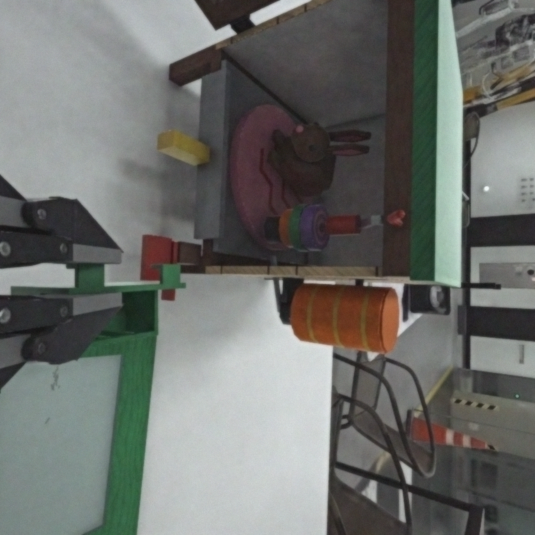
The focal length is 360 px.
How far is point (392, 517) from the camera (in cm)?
141.4
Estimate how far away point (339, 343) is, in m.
0.259
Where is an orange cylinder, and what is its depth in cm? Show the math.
Pixel: (310, 322)
Opposite edges: (290, 314), (399, 321)
Size in pixels = sqrt((399 - 290)**2 + (321 - 314)**2) = 109 px
True size ~ 7.9 cm
Depth = focal length * true size / size in pixels = 360 * 7.9 / 109 = 26.1 cm
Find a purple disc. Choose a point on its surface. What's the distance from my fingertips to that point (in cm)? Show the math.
Where the fingertips would meet: pixel (91, 278), depth ~ 16.3 cm
Purple disc: pixel (313, 220), depth ~ 26.7 cm
Forward = object depth - fingertip depth = 26.7 - 16.3 = 10.4 cm
Right of the fingertips ~ 11.2 cm
Down from the fingertips ~ -3.9 cm
Total distance = sqrt(forward**2 + right**2 + down**2) = sqrt(10.4**2 + 11.2**2 + (-3.9)**2) = 15.8 cm
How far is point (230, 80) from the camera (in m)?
0.280
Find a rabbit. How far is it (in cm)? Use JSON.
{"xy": [296, 154], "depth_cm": 31.1}
